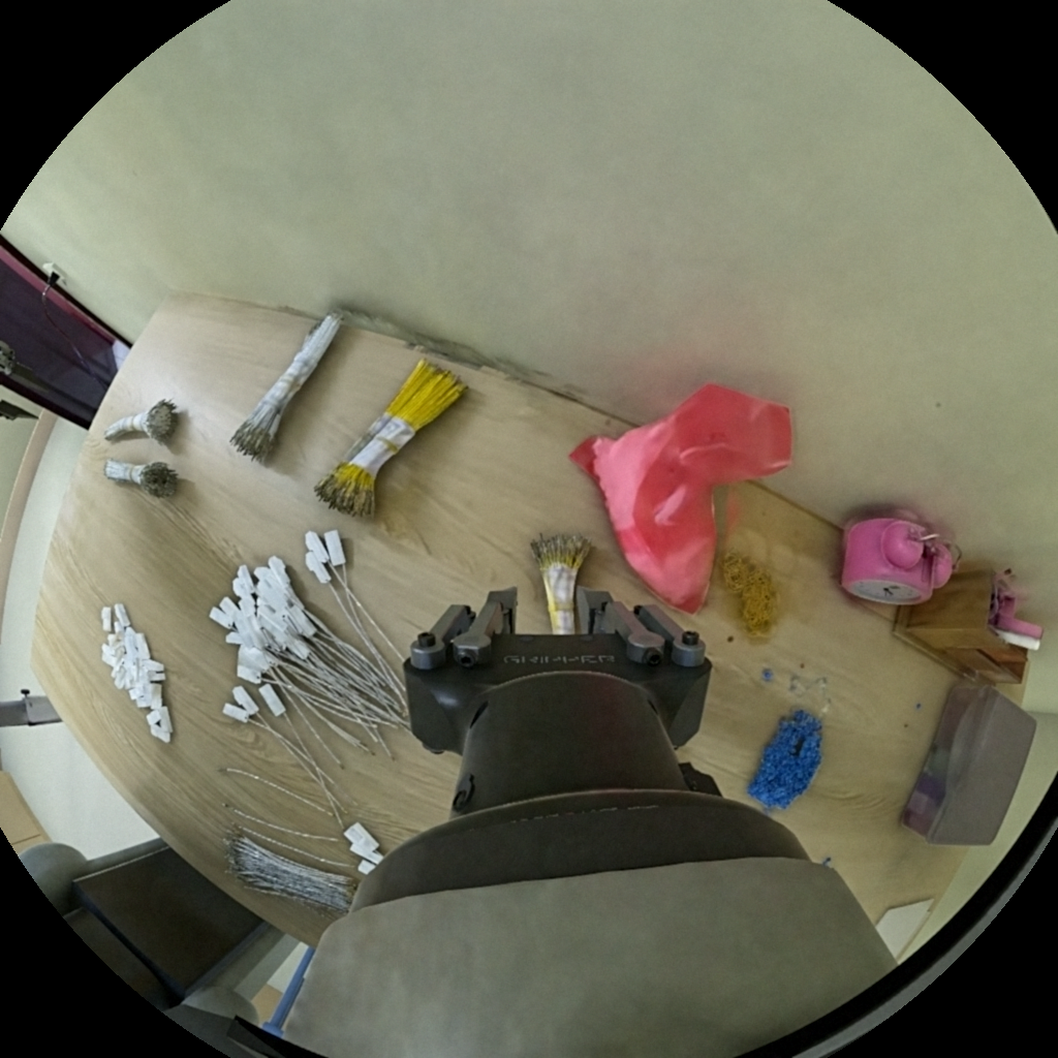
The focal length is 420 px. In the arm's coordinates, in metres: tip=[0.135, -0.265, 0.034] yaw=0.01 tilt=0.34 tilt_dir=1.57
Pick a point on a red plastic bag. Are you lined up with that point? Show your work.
Red plastic bag: at (645, 512)
Where the gripper would land: (542, 592)
Offset right in the picture ≈ 0.062 m
Offset up in the picture ≈ 0.047 m
Picture right, in the arm's axes = (cos(yaw), sin(yaw)) = (cos(0.01), sin(0.01)) = (1.000, 0.010)
Picture up, in the arm's axes = (-sin(yaw), cos(yaw)) = (-0.010, 1.000)
Move = offset right × picture right + offset up × picture up = 0.062 × (1.000, 0.010) + 0.047 × (-0.010, 1.000) = (0.062, 0.048) m
New position = tip + move = (0.135, -0.265) + (0.062, 0.048) = (0.197, -0.217) m
Distance to move = √(0.062² + 0.048²) = 0.078 m
Lined up (within 0.02 m)? 0.078 ≥ 0.02, so no
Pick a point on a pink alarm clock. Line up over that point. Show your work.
Pink alarm clock: at (875, 569)
Where the gripper would land: (542, 592)
Offset right in the picture ≈ 0.250 m
Offset up in the picture ≈ 0.006 m
Picture right, in the arm's axes = (cos(yaw), sin(yaw)) = (cos(0.01), sin(0.01)) = (1.000, 0.010)
Picture up, in the arm's axes = (-sin(yaw), cos(yaw)) = (-0.010, 1.000)
Move = offset right × picture right + offset up × picture up = 0.250 × (1.000, 0.010) + 0.006 × (-0.010, 1.000) = (0.250, 0.009) m
New position = tip + move = (0.135, -0.265) + (0.250, 0.009) = (0.385, -0.256) m
Distance to move = √(0.250² + 0.009²) = 0.250 m
Lined up to begin with (within 0.02 m)? 0.250 ≥ 0.02, so no
